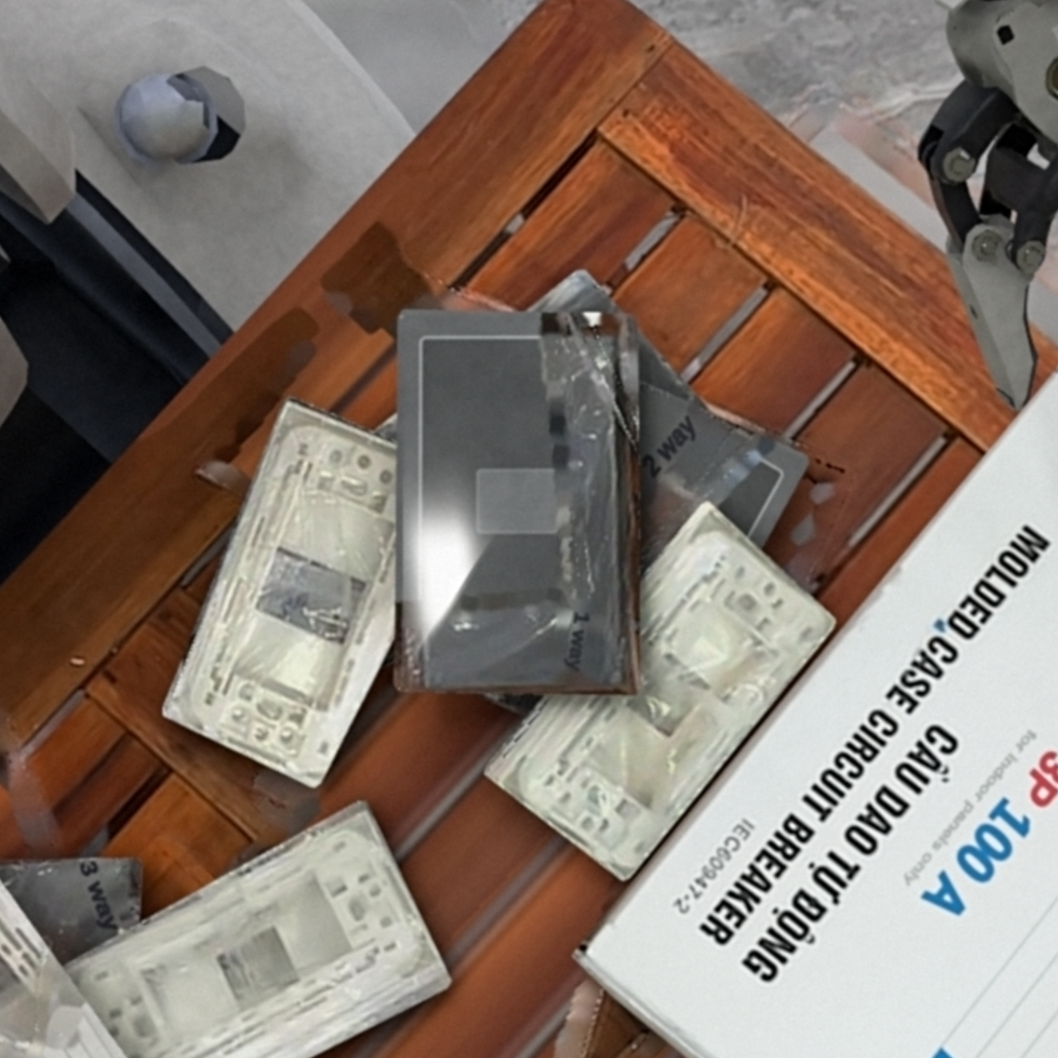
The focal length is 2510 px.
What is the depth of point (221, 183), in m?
1.192
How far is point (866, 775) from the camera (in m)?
0.854
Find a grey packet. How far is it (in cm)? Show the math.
Location: (551, 532)
Opposite edges: (517, 693), (521, 311)
Span in pixels = √((521 − 517)² + (693 − 311)²) = 382 px
Physical span ≈ 13.9 cm
Depth = focal length × physical span / span in pixels = 2510 × 13.9 / 382 = 91.3 cm
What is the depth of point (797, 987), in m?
0.843
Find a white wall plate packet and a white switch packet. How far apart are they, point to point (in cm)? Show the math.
White wall plate packet: pixel (329, 494), depth ≈ 93.1 cm
White switch packet: pixel (618, 747), depth ≈ 92.5 cm
Gap in the image plane ≈ 14.3 cm
Depth gap = 93.1 − 92.5 = 0.6 cm
Straight-line distance = √(gap in the image plane² + depth gap²) = √(14.3² + 0.6²) = 14.3 cm
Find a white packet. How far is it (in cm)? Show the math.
Location: (276, 917)
Opposite edges: (212, 881), (310, 1057)
Span in pixels = √((310 − 212)² + (1057 − 881)²) = 201 px
Physical span ≈ 7.5 cm
Depth = focal length × physical span / span in pixels = 2510 × 7.5 / 201 = 93.7 cm
